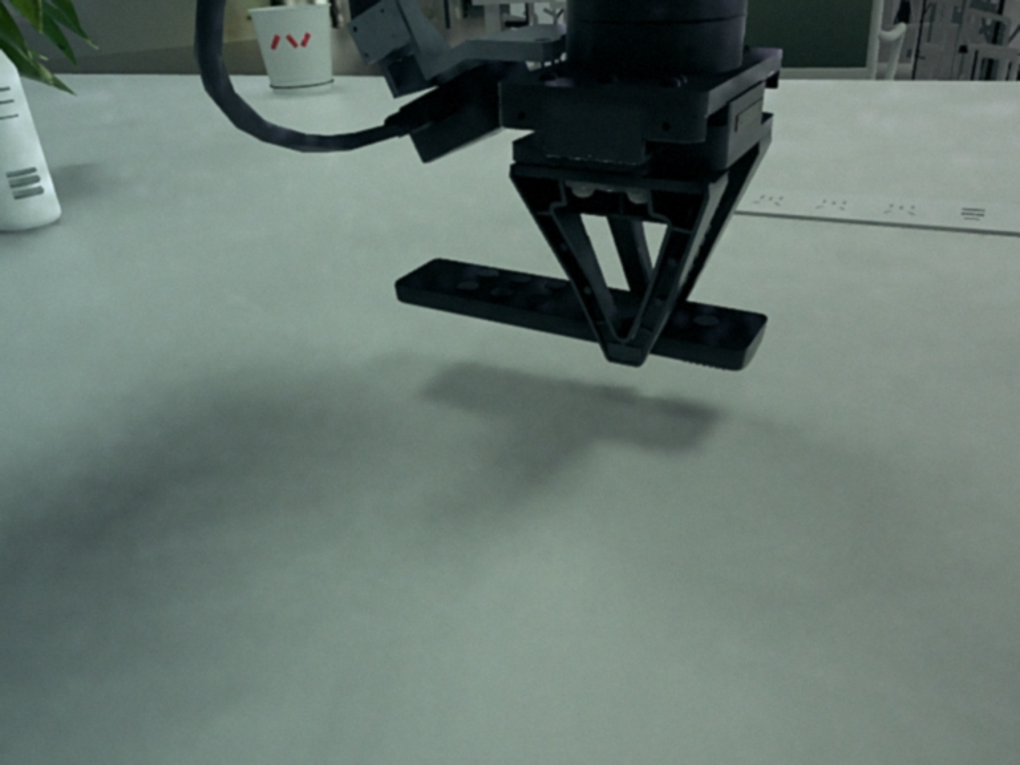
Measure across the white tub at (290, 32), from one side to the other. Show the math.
Physical size ≈ 9.7 cm
Edges: (261, 52), (330, 47)
Size in pixels = √((330 − 261)² + (52 − 47)²) = 69 px
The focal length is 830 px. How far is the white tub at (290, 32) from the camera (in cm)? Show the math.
Depth = focal length × physical size / size in pixels = 830 × 9.7 / 69 = 116.7 cm
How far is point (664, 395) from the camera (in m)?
0.335
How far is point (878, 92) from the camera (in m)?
0.931
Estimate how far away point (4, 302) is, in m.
0.484
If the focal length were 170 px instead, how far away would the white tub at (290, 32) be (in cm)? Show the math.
Depth = focal length × physical size / size in pixels = 170 × 9.7 / 69 = 23.9 cm
